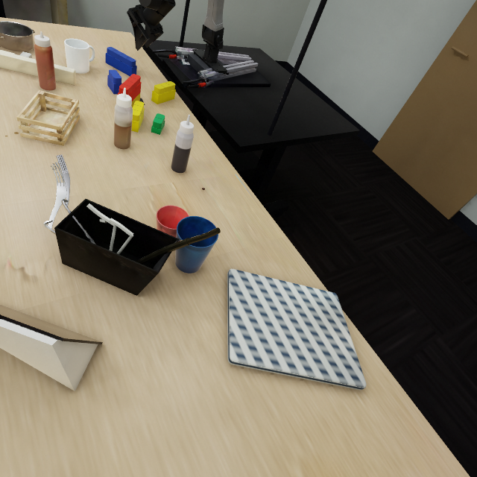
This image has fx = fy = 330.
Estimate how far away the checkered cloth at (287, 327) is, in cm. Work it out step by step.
True size ≈ 29.5 cm
Edges: (227, 315), (352, 340)
Size in the image = sqrt((352 - 227)^2 + (340 - 315)^2) = 127 px
Distance from the camera = focal length * true size / size in the image = 330 * 29.5 / 127 = 76.7 cm
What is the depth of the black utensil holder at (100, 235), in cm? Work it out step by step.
True size ≈ 14.8 cm
Edges: (69, 266), (111, 209)
Size in the image = sqrt((111 - 69)^2 + (266 - 209)^2) = 71 px
Distance from the camera = focal length * true size / size in the image = 330 * 14.8 / 71 = 68.8 cm
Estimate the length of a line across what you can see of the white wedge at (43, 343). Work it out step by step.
True size ≈ 8.4 cm
Edges: (35, 368), (51, 323)
Size in the image = sqrt((51 - 35)^2 + (368 - 323)^2) = 48 px
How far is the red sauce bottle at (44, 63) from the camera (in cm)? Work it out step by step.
True size ≈ 12.9 cm
Edges: (43, 47), (47, 90)
Size in the image = sqrt((47 - 43)^2 + (90 - 47)^2) = 43 px
Distance from the camera = focal length * true size / size in the image = 330 * 12.9 / 43 = 99.0 cm
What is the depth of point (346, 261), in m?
2.08
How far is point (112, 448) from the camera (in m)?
0.52
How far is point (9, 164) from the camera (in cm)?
82.9
